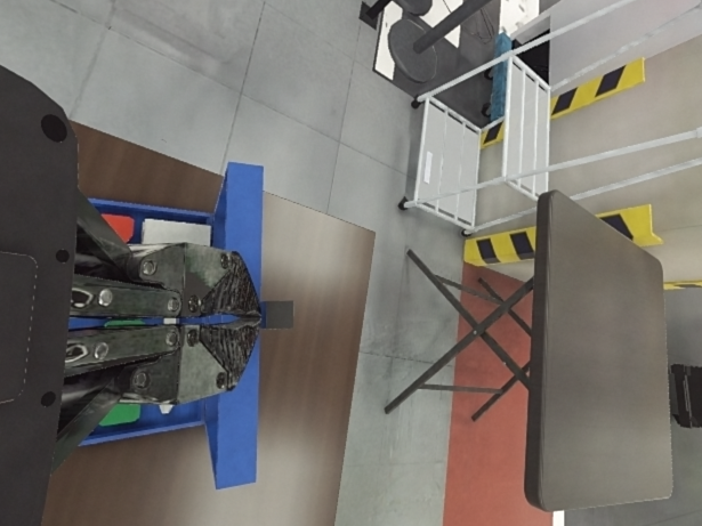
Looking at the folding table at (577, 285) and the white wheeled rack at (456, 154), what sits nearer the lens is the folding table.
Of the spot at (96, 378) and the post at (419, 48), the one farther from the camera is the post at (419, 48).
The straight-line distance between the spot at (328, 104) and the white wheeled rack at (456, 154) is 0.6 metres.
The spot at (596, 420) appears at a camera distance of 1.0 metres.
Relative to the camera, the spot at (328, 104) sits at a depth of 1.5 metres.
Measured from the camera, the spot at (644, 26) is 1.4 metres away.
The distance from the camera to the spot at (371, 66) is 1.7 metres.
